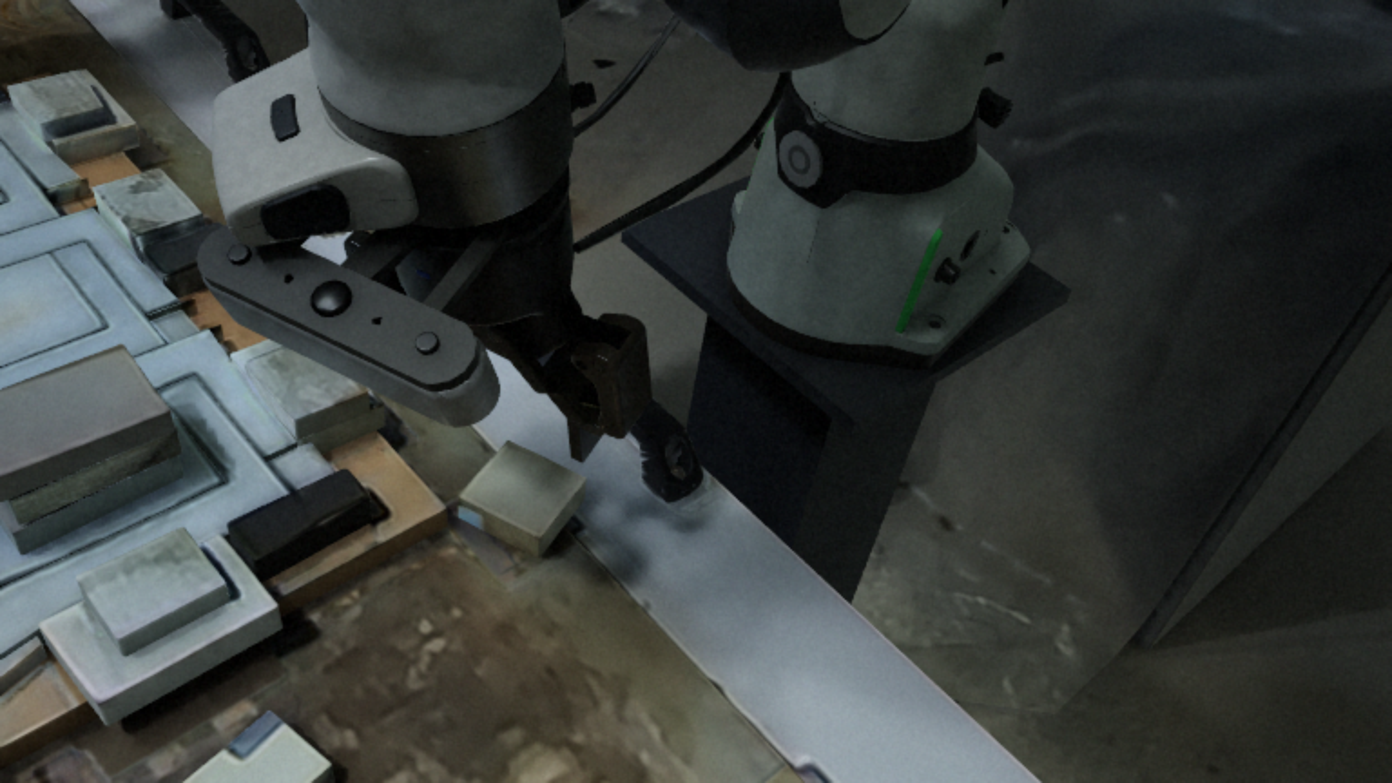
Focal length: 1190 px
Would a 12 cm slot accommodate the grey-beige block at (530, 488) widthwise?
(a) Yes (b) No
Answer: (a)
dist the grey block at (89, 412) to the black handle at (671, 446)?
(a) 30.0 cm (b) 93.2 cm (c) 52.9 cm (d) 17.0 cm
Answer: (a)
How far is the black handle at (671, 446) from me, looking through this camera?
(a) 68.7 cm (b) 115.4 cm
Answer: (a)
